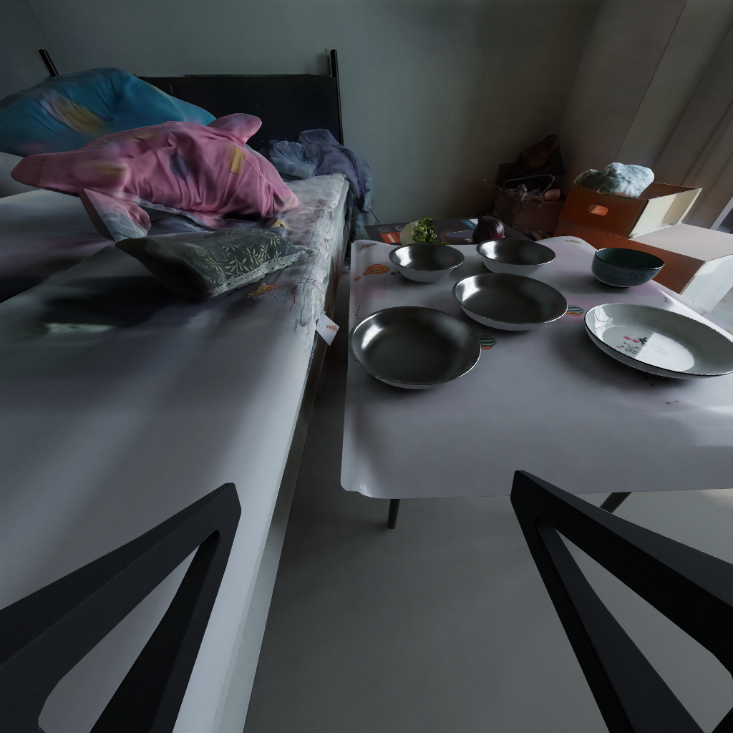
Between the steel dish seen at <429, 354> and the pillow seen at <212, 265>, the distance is 381 mm.
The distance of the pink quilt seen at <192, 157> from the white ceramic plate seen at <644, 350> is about 998 mm.
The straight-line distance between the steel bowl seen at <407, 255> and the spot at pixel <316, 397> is 564 mm.
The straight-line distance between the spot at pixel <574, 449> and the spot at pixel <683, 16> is 1798 mm.
